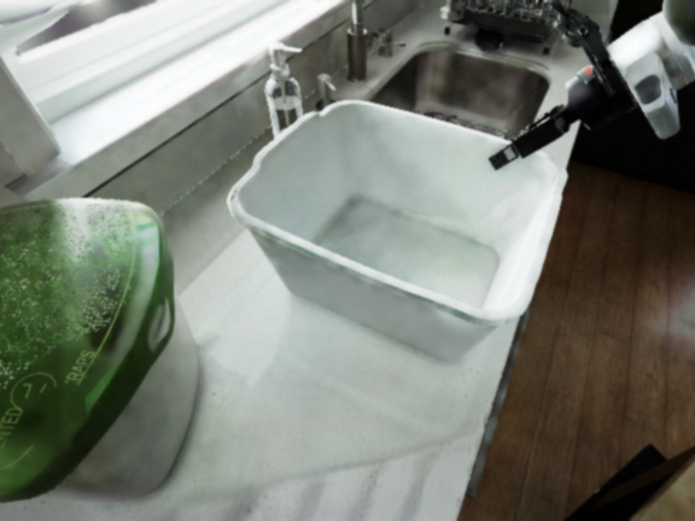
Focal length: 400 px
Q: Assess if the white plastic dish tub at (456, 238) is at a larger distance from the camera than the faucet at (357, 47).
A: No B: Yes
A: A: No
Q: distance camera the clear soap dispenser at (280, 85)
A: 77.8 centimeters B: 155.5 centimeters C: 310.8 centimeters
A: A: 77.8 centimeters
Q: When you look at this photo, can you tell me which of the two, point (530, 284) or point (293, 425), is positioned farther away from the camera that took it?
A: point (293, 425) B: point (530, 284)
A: A: point (293, 425)
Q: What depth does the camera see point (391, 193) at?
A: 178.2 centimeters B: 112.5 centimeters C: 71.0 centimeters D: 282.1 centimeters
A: C: 71.0 centimeters
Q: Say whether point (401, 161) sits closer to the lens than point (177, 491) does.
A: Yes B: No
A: B: No
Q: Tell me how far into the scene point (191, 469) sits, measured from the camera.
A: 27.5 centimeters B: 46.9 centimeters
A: B: 46.9 centimeters
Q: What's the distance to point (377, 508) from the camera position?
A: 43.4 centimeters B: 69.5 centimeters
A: A: 43.4 centimeters
